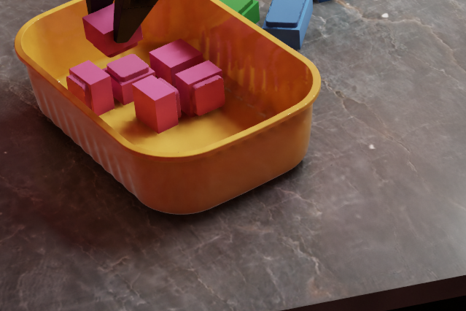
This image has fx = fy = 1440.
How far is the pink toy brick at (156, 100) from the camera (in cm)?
113.7
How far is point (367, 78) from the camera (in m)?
1.152
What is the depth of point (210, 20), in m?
1.162
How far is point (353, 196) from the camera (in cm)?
102.9
